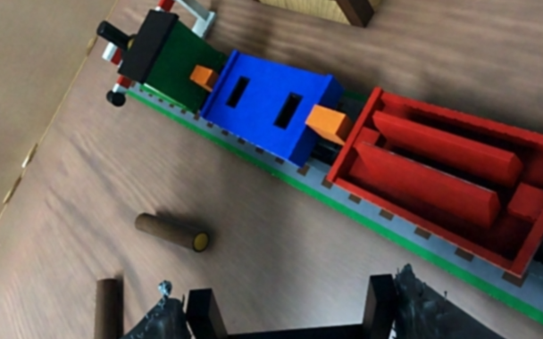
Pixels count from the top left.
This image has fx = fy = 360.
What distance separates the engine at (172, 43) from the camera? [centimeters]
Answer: about 27.2 cm
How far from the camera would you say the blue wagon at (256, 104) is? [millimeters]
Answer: about 247 mm
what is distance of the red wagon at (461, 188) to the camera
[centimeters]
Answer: about 13.3 cm
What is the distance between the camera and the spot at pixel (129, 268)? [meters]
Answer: about 0.355 m
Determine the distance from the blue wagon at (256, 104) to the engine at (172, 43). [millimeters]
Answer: about 83 mm
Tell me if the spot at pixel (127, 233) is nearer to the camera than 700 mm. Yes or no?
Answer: yes
